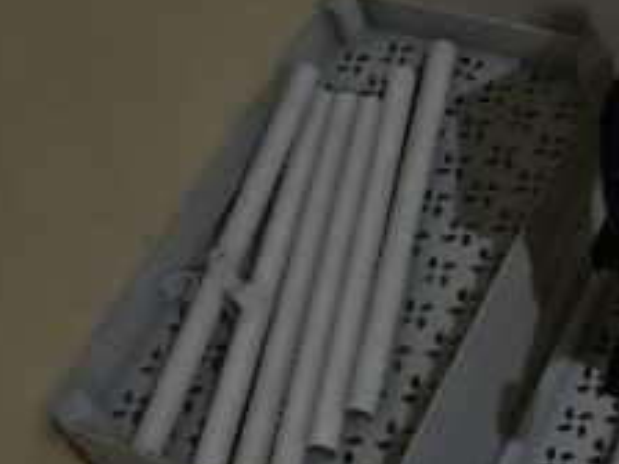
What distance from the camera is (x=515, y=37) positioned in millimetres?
807

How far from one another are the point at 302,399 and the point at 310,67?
0.23 metres

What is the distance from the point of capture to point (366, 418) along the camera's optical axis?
702mm

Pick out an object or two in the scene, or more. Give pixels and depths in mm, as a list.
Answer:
- white rod (396, 238): 748 mm

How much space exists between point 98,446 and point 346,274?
162mm

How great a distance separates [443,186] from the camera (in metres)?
0.78

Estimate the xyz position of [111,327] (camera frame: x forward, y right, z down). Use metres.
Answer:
(0.753, -0.108, 0.053)

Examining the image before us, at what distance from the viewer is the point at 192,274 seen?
0.78 m

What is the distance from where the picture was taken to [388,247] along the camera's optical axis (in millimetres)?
747

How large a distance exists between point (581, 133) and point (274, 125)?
0.19 metres

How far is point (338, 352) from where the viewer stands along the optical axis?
2.343 feet

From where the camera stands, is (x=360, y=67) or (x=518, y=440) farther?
(x=360, y=67)

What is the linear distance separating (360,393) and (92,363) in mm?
153

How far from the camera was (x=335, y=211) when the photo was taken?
773 millimetres

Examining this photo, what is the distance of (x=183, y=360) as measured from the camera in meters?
0.74

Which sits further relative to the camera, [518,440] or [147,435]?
[518,440]

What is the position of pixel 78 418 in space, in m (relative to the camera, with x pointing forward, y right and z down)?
(0.718, -0.120, 0.099)

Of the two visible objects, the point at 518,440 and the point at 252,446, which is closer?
the point at 252,446
